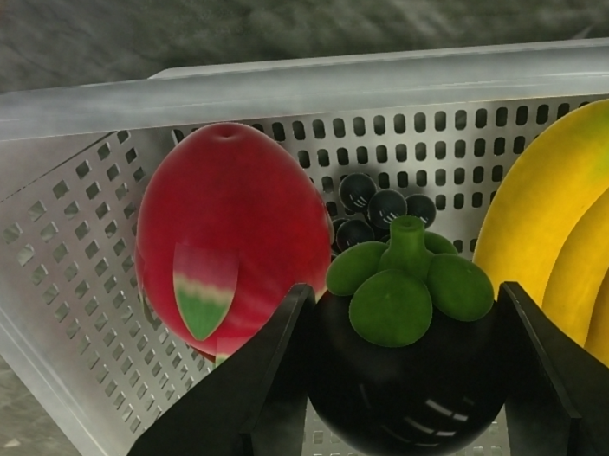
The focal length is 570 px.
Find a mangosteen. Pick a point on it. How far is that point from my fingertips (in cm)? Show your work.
Where the fingertips would meet: pixel (405, 319), depth ≈ 18.4 cm
Mangosteen: pixel (416, 374), depth ≈ 14.0 cm
Ahead = object depth − fingertip depth = 14.0 − 18.4 = -4.4 cm
Right of the fingertips ≈ 0.1 cm
Down from the fingertips ≈ 0.8 cm
Straight-line distance = √(ahead² + right² + down²) = √((-4.4)² + 0.1² + 0.8²) = 4.5 cm
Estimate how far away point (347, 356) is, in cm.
14.5
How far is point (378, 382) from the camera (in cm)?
14.1
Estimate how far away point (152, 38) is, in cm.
24.8
